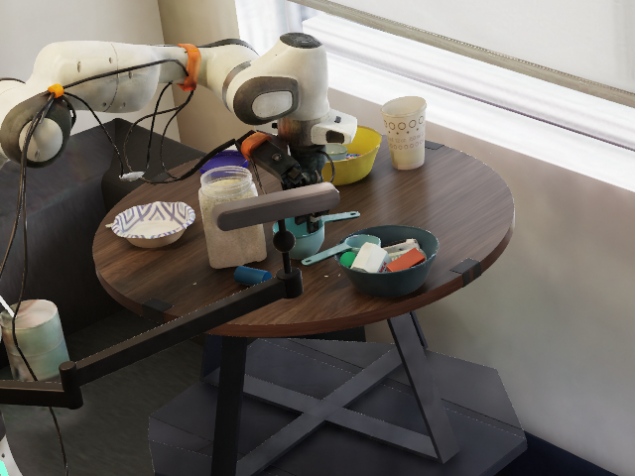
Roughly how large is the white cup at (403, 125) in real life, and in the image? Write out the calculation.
True span ≈ 14.0 cm
Edge pixels: (403, 96), (403, 169)
Span in pixels = 169 − 96 = 73 px
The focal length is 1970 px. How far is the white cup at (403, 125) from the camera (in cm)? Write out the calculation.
Depth = focal length × true span / span in pixels = 1970 × 14.0 / 73 = 377.8 cm
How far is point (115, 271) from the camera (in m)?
3.459
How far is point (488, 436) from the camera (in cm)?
363.5
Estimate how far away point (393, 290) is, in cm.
324.8
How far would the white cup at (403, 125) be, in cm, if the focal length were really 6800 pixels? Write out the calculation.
Depth = focal length × true span / span in pixels = 6800 × 14.0 / 73 = 1304.1 cm
